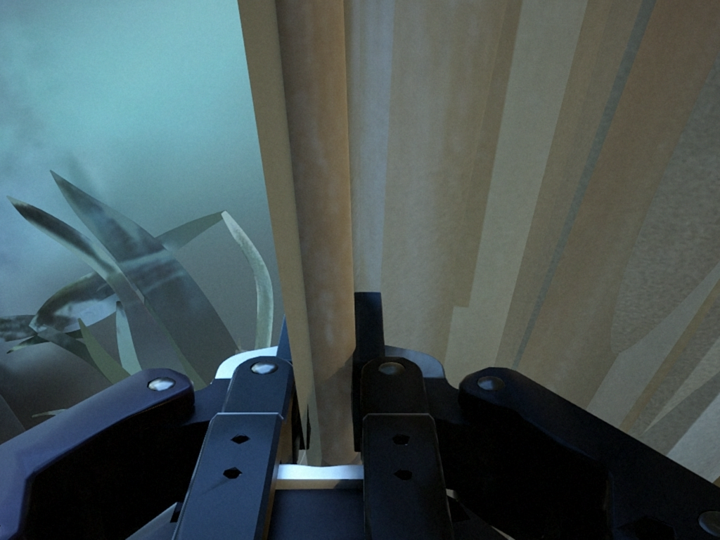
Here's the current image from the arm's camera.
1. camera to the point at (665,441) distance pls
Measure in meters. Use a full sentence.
The photo places the point at (665,441) at a depth of 0.357 m.
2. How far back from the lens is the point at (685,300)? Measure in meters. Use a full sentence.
The camera depth at the point at (685,300) is 0.267 m.
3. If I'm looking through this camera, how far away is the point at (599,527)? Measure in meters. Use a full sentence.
From the viewpoint of this photo, the point at (599,527) is 0.138 m away.
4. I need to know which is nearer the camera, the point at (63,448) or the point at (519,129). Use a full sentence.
In the depth comparison of the point at (63,448) and the point at (519,129), the closer one is the point at (63,448).
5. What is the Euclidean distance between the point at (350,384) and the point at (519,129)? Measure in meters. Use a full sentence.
Measured in 3D, the distance from the point at (350,384) to the point at (519,129) is 0.066 m.
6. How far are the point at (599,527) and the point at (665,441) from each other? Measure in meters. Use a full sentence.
The vector from the point at (599,527) to the point at (665,441) has a length of 0.241 m.
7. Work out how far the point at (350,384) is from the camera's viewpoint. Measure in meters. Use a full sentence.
The photo places the point at (350,384) at a depth of 0.177 m.
